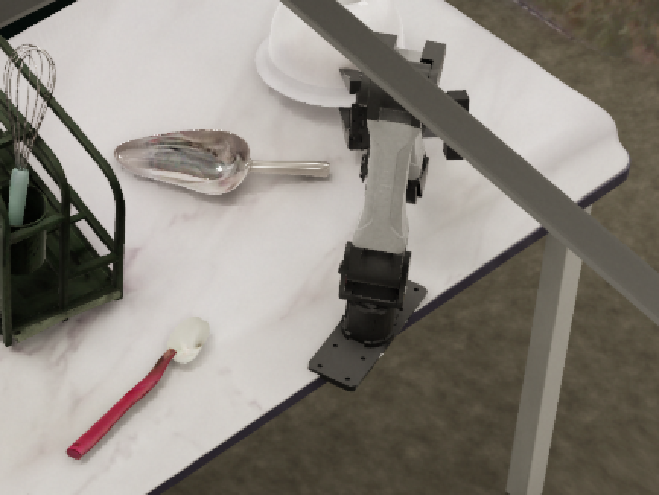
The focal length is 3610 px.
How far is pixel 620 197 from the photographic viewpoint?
576.3cm

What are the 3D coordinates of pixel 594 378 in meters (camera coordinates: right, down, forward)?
(0.403, 0.199, 5.494)

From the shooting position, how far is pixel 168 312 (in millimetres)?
4577

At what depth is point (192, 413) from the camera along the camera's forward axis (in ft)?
14.649

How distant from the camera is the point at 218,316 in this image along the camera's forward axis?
457.9 cm

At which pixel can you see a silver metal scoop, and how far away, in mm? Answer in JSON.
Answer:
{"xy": [215, 156], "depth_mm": 4764}

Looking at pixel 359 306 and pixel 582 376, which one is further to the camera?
pixel 582 376

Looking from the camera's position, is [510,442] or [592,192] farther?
[510,442]

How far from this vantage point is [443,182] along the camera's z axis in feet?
15.646

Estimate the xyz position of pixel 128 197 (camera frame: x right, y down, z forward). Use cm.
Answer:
(-26.2, -6.5, 471.1)

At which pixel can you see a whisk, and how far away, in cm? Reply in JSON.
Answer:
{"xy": [14, 217], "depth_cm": 442.7}

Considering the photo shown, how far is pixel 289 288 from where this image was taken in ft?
15.156

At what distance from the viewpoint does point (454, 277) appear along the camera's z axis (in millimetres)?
4651

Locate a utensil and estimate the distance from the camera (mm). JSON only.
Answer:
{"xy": [197, 332], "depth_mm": 4546}

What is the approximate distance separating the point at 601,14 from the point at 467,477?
3.448 feet

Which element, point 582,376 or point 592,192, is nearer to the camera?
point 592,192

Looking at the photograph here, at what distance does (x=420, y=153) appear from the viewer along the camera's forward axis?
4.538m

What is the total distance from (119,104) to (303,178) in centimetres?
27.6

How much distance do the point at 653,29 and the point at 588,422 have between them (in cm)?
88.6

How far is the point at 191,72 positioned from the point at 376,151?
1.849 ft
